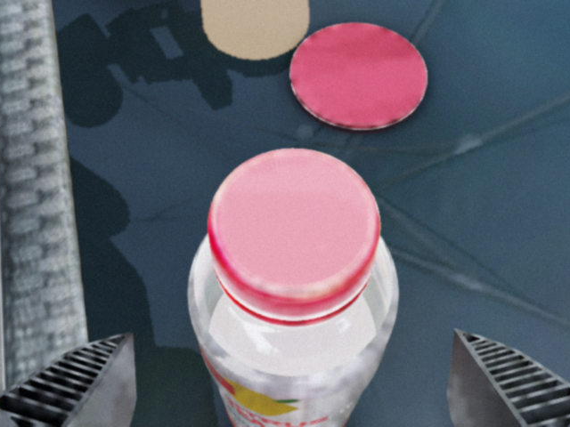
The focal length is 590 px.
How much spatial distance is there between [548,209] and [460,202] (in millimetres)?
49

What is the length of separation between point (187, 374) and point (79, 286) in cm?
7.5

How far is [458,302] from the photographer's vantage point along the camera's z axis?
0.305 meters

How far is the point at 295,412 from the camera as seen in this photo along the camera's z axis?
171 millimetres

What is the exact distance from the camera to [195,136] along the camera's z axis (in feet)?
1.173

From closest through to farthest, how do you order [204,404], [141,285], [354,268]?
[354,268]
[204,404]
[141,285]

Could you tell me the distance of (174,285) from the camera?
0.311m

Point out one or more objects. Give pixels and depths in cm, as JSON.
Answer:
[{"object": "red round coaster", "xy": [349, 87], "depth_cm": 37.0}]

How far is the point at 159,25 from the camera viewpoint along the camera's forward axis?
0.403 metres

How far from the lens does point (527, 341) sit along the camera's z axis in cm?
29.5

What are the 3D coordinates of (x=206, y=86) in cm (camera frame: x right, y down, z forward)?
(-5.0, -8.0, 37.7)

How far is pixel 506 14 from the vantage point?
0.408 meters

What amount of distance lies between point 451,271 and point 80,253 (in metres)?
0.198

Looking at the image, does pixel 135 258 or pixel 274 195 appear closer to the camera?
pixel 274 195

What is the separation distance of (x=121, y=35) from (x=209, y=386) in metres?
0.244

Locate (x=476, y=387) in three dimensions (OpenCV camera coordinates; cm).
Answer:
(5.1, 4.6, 15.6)

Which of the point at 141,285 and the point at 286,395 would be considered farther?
the point at 141,285

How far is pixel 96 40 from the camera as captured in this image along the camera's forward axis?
39.6cm
